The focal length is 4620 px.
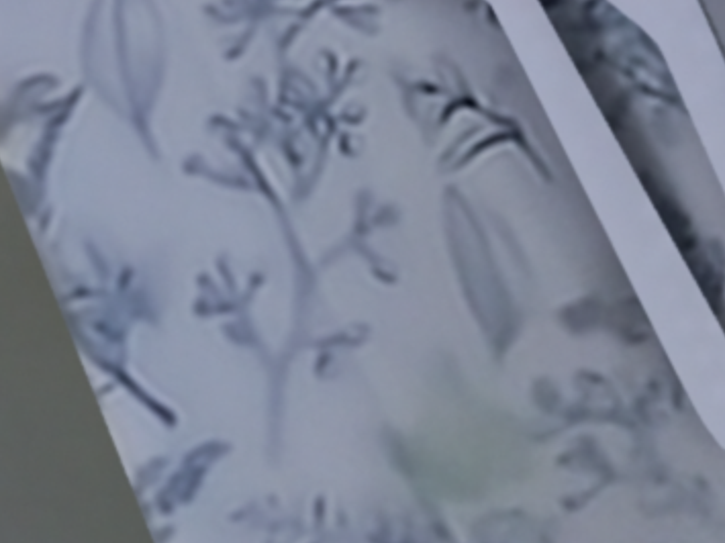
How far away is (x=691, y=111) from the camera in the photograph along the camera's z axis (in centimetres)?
89.2

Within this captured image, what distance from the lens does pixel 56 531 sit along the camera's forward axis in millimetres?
1659

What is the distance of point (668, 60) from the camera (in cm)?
89.4

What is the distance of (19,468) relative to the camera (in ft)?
5.460

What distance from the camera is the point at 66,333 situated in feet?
5.487

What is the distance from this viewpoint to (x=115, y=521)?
1658 mm

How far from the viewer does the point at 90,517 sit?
5.443 ft

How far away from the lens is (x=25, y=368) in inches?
65.80
